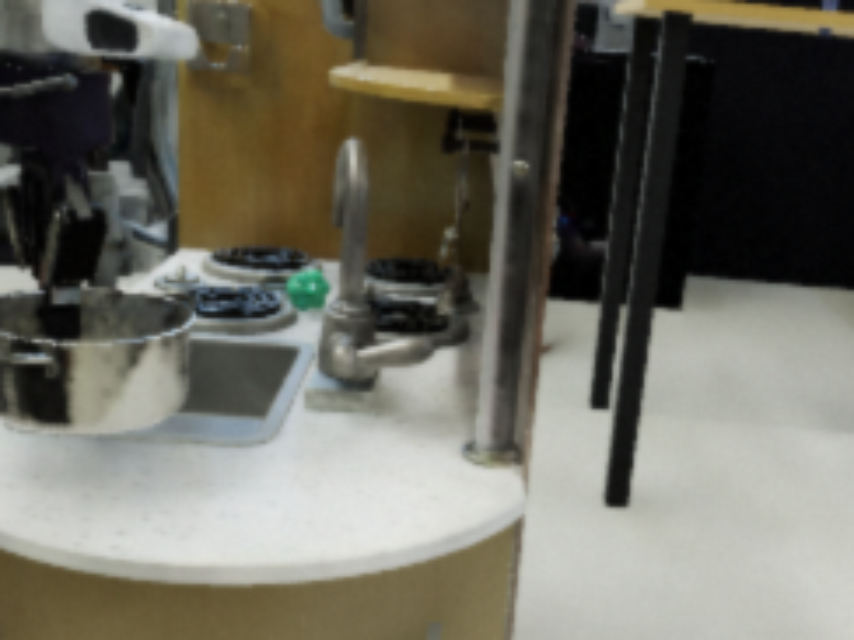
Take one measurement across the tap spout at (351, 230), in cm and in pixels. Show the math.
True size ~ 12.3 cm
Edges: (351, 140), (351, 303)
Apparent size = 303 - 140 = 163 px
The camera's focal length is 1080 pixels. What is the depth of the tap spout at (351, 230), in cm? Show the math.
Depth = focal length * true size / apparent size = 1080 * 12.3 / 163 = 81.5 cm
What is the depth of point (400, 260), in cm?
126.7
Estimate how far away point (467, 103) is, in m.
0.704
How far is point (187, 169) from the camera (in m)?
1.267
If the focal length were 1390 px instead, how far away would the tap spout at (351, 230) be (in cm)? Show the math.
Depth = focal length * true size / apparent size = 1390 * 12.3 / 163 = 104.9 cm
